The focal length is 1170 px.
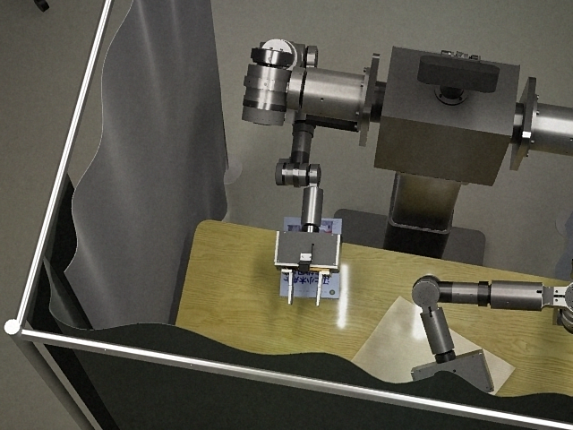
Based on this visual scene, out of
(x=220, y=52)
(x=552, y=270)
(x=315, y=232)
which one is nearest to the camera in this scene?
(x=315, y=232)

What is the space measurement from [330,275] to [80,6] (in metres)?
1.81

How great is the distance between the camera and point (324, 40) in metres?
4.02

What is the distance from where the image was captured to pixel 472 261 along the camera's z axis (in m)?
3.66

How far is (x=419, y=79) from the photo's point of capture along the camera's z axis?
2280mm

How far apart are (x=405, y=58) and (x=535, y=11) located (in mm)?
1749

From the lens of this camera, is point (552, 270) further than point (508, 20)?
No

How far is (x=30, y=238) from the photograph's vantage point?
374.2 cm

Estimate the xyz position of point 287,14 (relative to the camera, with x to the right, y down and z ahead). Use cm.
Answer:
(0.5, -69.3, 405.9)

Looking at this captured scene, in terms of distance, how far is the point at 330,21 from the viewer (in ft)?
13.28

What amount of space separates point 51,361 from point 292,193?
0.93m

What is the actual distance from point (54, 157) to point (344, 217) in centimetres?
97.7

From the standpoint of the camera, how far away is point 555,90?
3.94 metres

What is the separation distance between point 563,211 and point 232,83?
1.17 meters

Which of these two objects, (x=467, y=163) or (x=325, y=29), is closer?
(x=467, y=163)

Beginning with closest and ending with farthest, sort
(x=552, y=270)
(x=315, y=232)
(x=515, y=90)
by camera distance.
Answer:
(x=515, y=90)
(x=315, y=232)
(x=552, y=270)

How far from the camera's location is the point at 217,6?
4.07 meters

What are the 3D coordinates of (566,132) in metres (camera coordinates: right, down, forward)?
(0.587, -0.174, 2.459)

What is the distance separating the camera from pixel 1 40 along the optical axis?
402.4 centimetres

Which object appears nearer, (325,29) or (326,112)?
(326,112)

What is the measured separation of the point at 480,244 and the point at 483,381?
1.34 metres

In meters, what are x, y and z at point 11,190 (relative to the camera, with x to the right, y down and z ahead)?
(-0.894, -0.080, 3.808)

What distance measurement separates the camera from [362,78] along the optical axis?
98.87 inches
